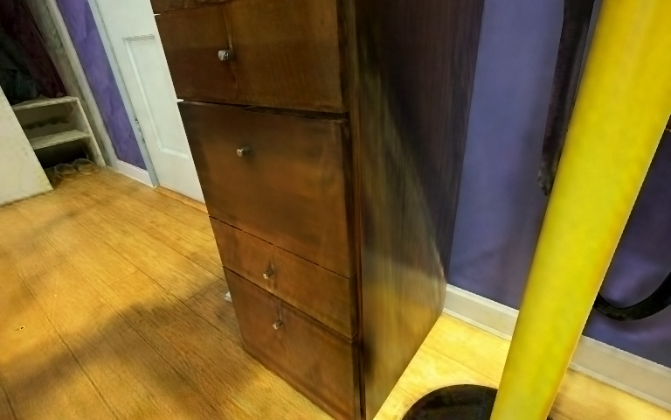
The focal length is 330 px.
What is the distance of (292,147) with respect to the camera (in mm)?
425

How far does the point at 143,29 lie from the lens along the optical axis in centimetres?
130.0

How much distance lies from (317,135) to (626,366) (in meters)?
0.794

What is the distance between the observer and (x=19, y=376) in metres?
0.820

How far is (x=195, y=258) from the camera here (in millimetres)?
1222

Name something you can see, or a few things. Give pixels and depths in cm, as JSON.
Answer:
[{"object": "drawer", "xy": [284, 338], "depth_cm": 67.5}]

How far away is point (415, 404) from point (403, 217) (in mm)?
421

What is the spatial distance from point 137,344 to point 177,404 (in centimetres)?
25.0

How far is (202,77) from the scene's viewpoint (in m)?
0.489

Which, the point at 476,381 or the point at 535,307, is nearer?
the point at 535,307

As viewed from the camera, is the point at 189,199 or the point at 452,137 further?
the point at 189,199

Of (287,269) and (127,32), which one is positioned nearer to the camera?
(287,269)

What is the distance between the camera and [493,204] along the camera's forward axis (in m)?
0.721

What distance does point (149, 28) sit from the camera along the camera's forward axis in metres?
1.270

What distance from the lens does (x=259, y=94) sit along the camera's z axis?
0.427m

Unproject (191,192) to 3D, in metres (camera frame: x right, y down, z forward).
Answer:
(-0.712, -0.089, 1.635)

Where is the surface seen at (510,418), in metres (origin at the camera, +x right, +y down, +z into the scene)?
(0.233, 0.278, 0.439)

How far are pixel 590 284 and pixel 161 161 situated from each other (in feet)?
6.020
